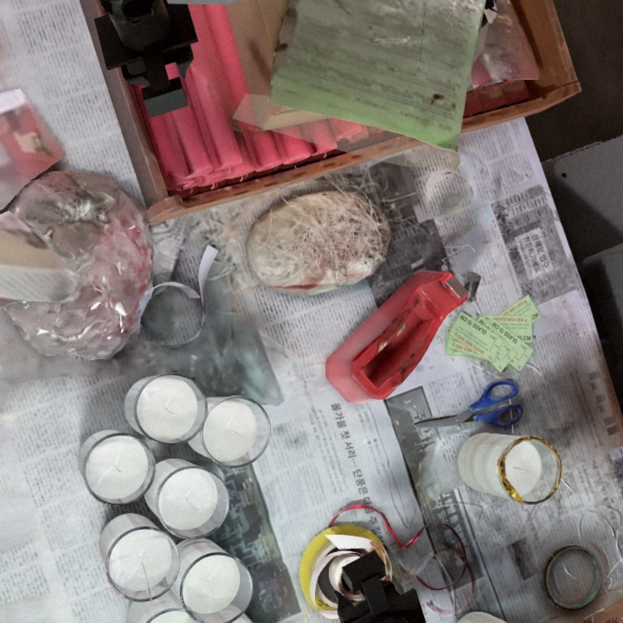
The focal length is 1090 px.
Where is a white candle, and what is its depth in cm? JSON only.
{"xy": [176, 401], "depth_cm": 124.7}
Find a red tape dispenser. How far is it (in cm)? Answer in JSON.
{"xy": [386, 337], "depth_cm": 132.4}
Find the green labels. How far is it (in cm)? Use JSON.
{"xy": [470, 330], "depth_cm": 145.3}
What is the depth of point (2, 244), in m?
1.270
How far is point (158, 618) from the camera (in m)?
1.229
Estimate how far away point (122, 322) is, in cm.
131.6
